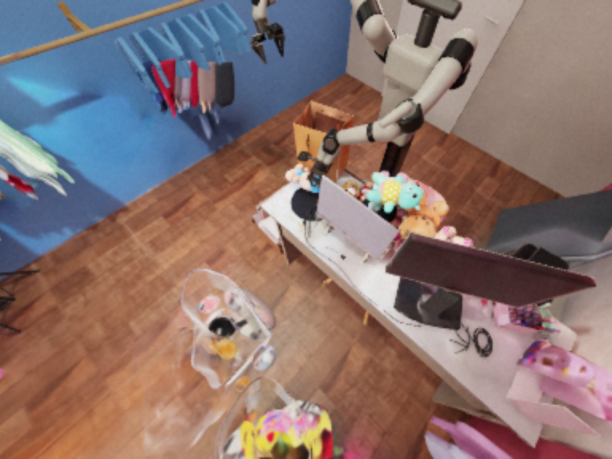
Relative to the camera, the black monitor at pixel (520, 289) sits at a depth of 0.66 meters.
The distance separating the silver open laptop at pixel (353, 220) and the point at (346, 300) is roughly 0.99 meters.
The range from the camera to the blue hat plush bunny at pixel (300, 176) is 1.20 meters.
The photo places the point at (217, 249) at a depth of 1.98 meters.
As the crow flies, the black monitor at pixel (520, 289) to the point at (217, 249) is 1.83 meters.
